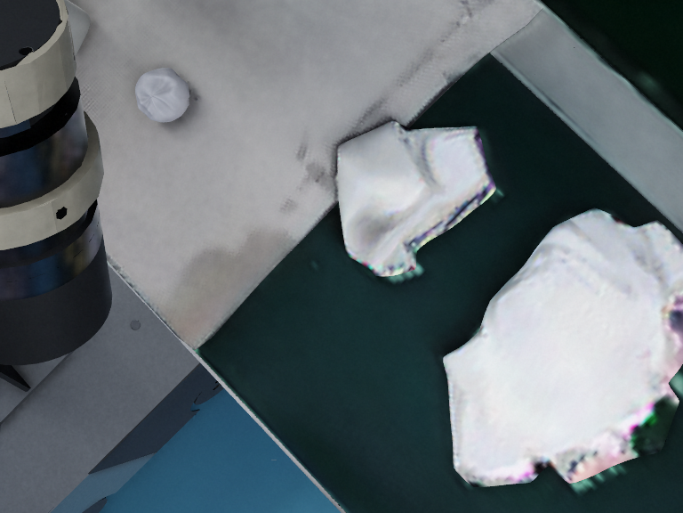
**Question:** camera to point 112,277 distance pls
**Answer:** around 54.2 in

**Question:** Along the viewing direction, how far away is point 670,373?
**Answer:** around 31.0 in

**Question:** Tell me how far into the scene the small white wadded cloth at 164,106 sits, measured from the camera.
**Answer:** around 32.9 in

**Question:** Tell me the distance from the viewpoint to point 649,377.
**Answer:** around 31.1 in

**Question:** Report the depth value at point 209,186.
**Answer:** around 33.9 in

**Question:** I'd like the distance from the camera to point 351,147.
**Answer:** around 32.8 in

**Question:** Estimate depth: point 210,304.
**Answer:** around 33.7 in

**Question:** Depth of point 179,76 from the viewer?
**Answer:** around 33.7 in

